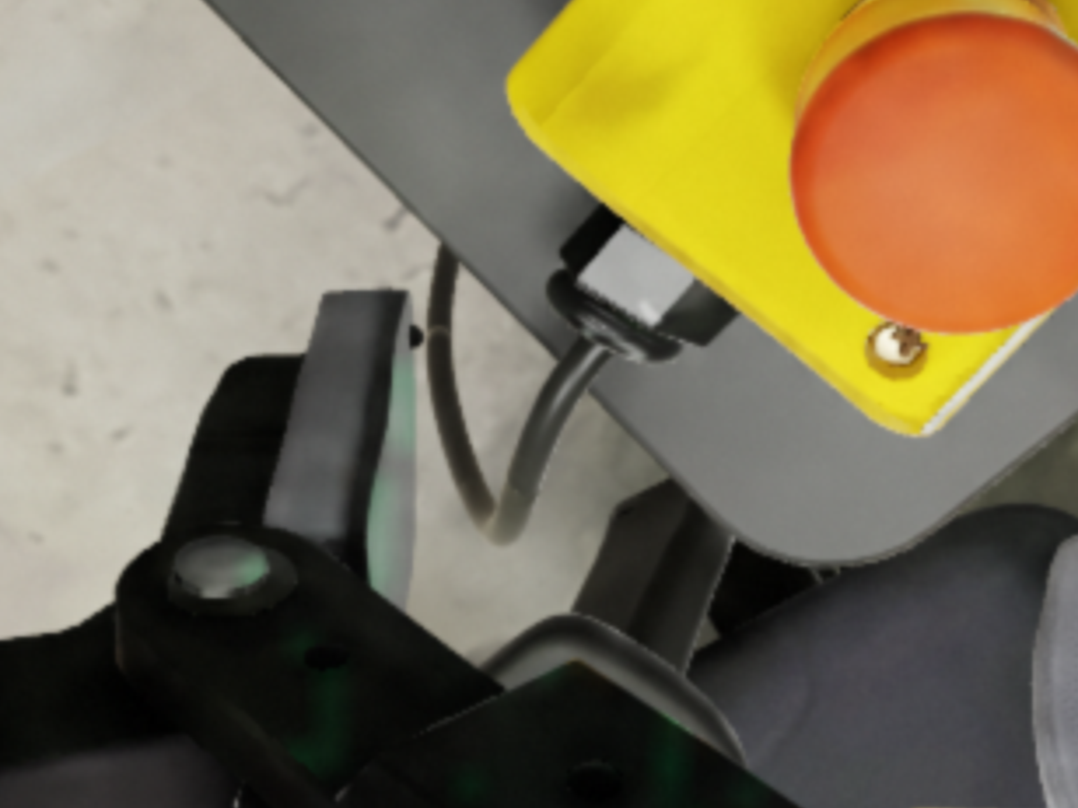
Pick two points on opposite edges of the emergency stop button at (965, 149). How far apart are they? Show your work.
True size ≈ 3.6 cm
Edge pixels: (833, 282), (1074, 42)
Apparent size = √((1074 - 833)² + (282 - 42)²) = 340 px
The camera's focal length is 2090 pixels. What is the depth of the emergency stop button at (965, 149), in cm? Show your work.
Depth = focal length × true size / apparent size = 2090 × 3.6 / 340 = 22.1 cm
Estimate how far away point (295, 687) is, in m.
0.104
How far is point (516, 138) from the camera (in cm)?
32.7
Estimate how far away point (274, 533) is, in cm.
11.6
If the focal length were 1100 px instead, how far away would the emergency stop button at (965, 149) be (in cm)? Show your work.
Depth = focal length × true size / apparent size = 1100 × 3.6 / 340 = 11.6 cm
